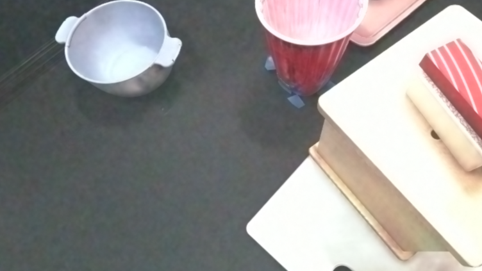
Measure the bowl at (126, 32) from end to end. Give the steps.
Physical span ≈ 12.0 cm
Endpoints: (80, 77), (161, 15)
Apparent span = √((161 - 80)² + (77 - 15)²) = 102 px
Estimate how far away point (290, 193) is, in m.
0.287
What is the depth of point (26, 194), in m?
0.308
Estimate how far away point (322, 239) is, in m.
0.271
